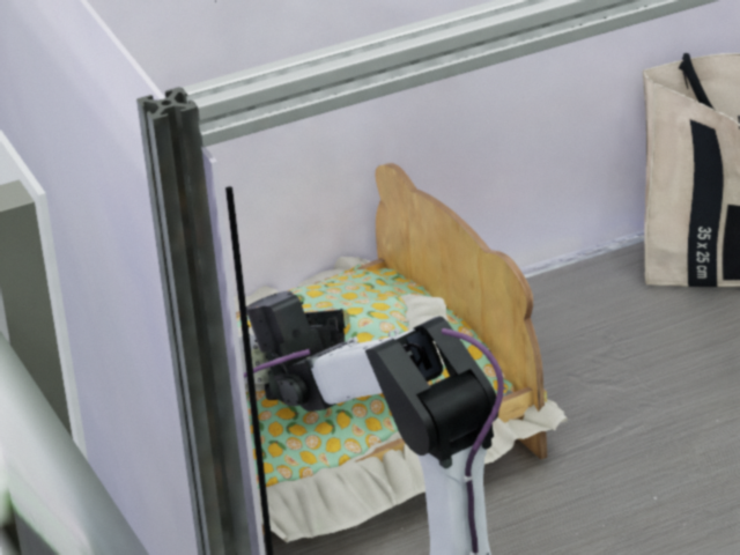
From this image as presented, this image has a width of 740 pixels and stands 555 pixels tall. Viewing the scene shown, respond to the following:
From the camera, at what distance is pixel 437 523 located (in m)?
3.131

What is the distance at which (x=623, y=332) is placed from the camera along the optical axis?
12.638 feet

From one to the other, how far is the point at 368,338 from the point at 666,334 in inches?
20.45

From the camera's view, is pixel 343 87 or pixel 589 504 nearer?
pixel 343 87

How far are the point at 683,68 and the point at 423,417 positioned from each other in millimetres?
1039

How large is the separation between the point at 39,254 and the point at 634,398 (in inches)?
57.00

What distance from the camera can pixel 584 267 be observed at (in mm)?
3988

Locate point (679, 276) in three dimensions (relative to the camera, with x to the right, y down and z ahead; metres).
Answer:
(0.413, -0.001, 3.926)

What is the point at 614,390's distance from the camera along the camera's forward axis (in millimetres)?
3745

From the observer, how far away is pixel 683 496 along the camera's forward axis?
355.1cm

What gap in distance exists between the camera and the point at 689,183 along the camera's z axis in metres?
3.890

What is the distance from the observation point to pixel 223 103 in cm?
242.5

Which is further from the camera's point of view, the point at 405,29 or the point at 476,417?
the point at 476,417

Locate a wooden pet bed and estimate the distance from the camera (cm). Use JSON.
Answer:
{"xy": [442, 261], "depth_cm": 369.5}

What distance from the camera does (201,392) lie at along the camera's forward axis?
2559 mm

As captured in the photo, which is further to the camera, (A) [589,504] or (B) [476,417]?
(A) [589,504]

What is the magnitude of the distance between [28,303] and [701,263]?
64.38 inches

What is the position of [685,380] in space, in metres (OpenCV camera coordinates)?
(0.401, 0.132, 3.750)
